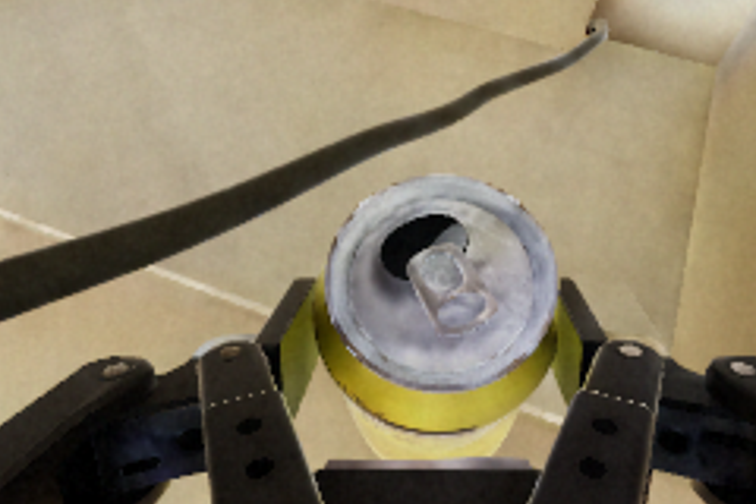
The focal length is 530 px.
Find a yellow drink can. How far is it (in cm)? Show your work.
Position in the image: (401, 291)
Edges: (312, 316), (557, 316)
Apparent size = 557 - 312 = 245 px
Actual size ≈ 5.9 cm
Distance = focal length × actual size / apparent size = 530 × 5.9 / 245 = 12.8 cm
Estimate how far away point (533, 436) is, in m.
0.26
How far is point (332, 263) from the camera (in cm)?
12.4
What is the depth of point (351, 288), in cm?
12.5
